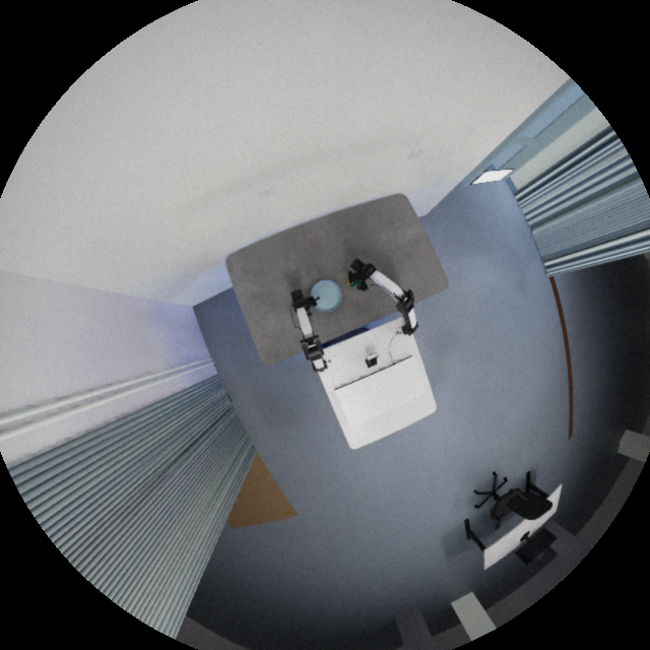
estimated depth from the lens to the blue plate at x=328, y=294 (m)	1.48
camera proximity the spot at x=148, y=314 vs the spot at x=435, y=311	spot at x=148, y=314
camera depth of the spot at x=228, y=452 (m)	1.61
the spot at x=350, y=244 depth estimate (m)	1.49
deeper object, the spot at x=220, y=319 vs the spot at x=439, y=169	spot at x=220, y=319
